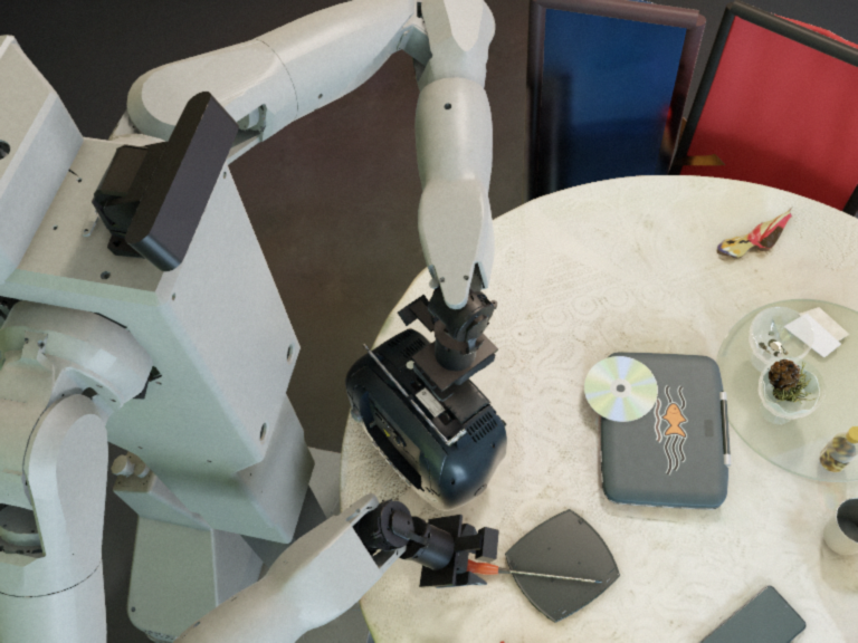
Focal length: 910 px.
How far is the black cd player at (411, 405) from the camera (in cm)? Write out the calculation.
Real size ≈ 27.2 cm
Opposite edges: (363, 355), (487, 484)
Apparent size = √((487 - 363)² + (484 - 355)²) = 179 px
Distance = focal length × real size / apparent size = 910 × 27.2 / 179 = 138.3 cm
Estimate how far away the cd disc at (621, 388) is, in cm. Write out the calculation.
Real size ≈ 11.9 cm
Opposite edges: (588, 372), (653, 405)
Apparent size = √((653 - 588)² + (405 - 372)²) = 73 px
Distance = focal length × real size / apparent size = 910 × 11.9 / 73 = 148.3 cm
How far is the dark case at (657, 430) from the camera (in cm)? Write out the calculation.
Real size ≈ 20.3 cm
Opposite edges: (601, 428), (729, 433)
Apparent size = √((729 - 601)² + (433 - 428)²) = 128 px
Distance = focal length × real size / apparent size = 910 × 20.3 / 128 = 144.3 cm
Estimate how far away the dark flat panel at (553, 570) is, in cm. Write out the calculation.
Real size ≈ 15.1 cm
Opposite edges: (521, 592), (602, 538)
Apparent size = √((602 - 521)² + (592 - 538)²) = 97 px
Distance = focal length × real size / apparent size = 910 × 15.1 / 97 = 141.7 cm
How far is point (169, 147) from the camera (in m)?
0.823
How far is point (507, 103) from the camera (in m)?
2.983
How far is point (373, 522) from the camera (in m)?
1.218
